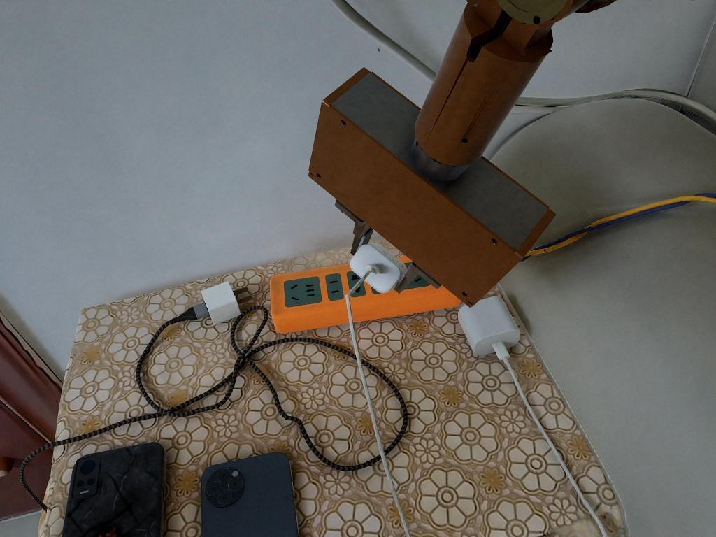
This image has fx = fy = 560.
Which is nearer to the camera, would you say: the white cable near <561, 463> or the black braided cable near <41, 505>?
The white cable, it seems.
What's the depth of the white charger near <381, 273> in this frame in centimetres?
46.6 cm, roughly.
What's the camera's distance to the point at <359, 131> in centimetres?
About 34.4 cm from the camera.
